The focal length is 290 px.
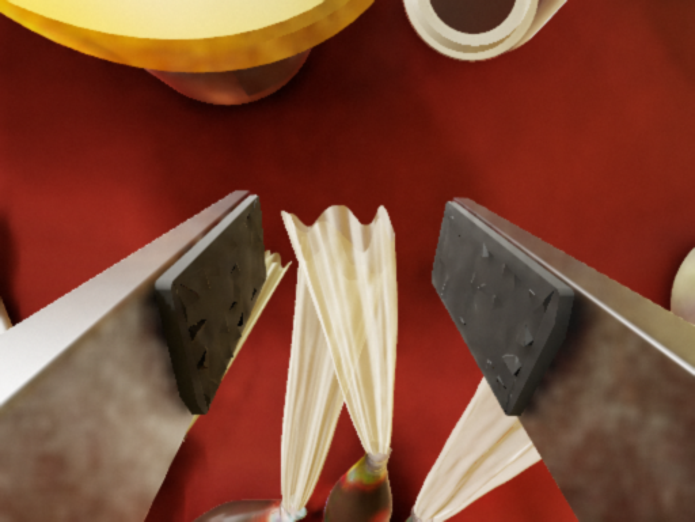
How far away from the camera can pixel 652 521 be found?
27 millimetres

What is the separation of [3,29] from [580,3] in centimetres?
25.3

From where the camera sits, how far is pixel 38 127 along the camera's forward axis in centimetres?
12.6

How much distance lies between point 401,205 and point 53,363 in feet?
0.41

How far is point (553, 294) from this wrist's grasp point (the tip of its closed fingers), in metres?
0.05

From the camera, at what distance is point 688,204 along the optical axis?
0.14 meters

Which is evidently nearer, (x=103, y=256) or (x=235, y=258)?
(x=235, y=258)

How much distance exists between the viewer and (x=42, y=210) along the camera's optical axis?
12.7cm

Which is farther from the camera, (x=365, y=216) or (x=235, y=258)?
(x=365, y=216)

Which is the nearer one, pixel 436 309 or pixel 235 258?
pixel 235 258

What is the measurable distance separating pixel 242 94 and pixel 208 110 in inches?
0.87

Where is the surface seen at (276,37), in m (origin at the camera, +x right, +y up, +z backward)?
(-0.016, 0.051, -0.067)

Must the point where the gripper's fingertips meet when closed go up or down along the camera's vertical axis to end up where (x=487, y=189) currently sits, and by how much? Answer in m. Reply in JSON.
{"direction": "up", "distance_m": 0.027}

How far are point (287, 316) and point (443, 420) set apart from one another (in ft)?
0.28

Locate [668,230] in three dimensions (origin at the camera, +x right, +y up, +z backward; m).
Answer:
(0.151, 0.014, -0.138)

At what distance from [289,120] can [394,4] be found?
6.9 cm

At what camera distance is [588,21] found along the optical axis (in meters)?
0.13

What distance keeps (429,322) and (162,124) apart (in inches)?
5.82

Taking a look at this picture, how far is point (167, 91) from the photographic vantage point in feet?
0.42

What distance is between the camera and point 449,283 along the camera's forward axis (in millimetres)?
71

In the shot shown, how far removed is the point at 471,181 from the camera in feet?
0.44

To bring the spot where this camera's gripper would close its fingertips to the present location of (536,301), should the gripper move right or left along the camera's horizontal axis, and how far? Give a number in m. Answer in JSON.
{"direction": "right", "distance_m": 0.025}

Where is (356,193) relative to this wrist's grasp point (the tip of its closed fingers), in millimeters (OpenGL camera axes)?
(3, 25, -52)

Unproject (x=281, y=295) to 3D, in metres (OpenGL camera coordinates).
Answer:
(-0.030, -0.016, -0.132)

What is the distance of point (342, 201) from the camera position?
13.2 cm
